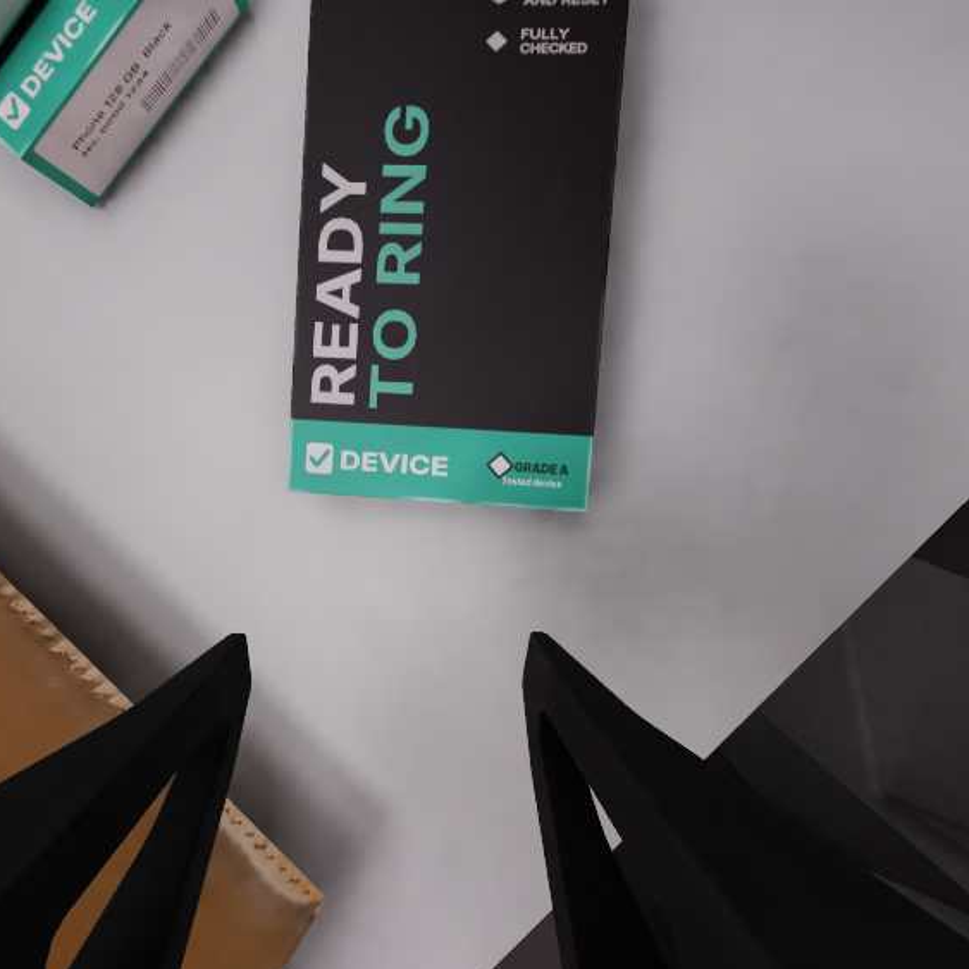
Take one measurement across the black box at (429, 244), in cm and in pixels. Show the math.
Physical size ≈ 10.4 cm
Endpoints: (299, 236), (607, 256)
Size in pixels = sqrt((607 - 299)^2 + (256 - 236)^2) = 309 px
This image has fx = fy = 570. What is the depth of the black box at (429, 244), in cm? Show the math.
Depth = focal length * physical size / size in pixels = 570 * 10.4 / 309 = 19.2 cm
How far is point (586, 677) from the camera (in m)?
0.09
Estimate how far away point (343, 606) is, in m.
0.24
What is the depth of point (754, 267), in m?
0.22
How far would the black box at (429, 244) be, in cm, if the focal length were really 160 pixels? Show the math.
Depth = focal length * physical size / size in pixels = 160 * 10.4 / 309 = 5.4 cm
